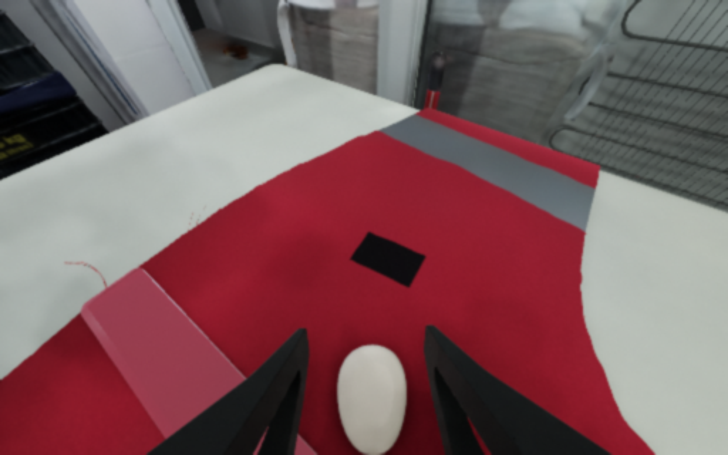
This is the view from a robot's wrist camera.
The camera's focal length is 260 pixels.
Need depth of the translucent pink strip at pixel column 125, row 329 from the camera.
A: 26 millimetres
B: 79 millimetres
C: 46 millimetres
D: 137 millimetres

D

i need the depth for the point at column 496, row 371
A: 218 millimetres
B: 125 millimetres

B

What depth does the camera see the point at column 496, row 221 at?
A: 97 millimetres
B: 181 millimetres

B

